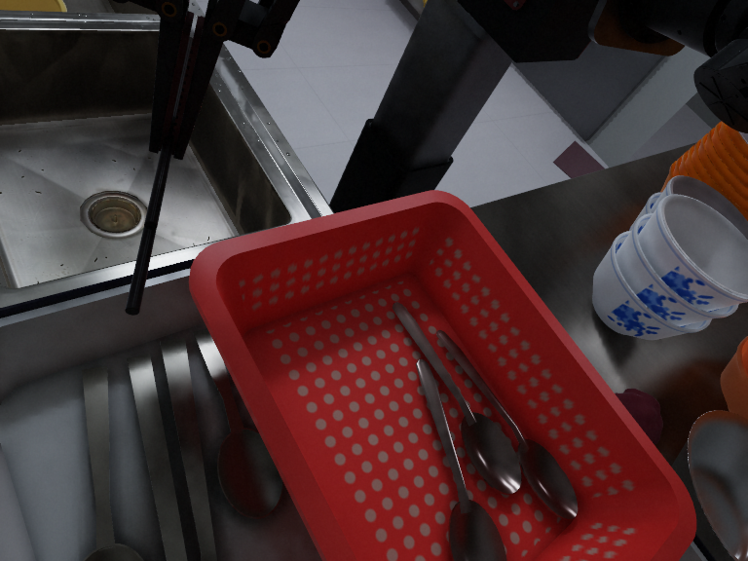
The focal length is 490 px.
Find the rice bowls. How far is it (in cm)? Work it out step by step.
Pixel: (685, 269)
Edge pixels: (610, 328), (734, 225)
Span in pixels = sqrt((734 - 610)^2 + (328 - 225)^2) = 161 px
True span: about 14.3 cm
Depth = focal length * true span / span in pixels = 490 * 14.3 / 161 = 43.5 cm
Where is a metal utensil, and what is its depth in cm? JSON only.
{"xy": [186, 413], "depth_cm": 28.9}
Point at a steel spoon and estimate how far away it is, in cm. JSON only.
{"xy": [475, 521], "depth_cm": 31.6}
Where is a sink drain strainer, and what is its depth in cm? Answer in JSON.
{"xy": [109, 209], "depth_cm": 94.1}
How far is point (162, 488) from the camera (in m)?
0.259
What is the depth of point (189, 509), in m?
0.271
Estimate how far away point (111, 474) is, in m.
0.266
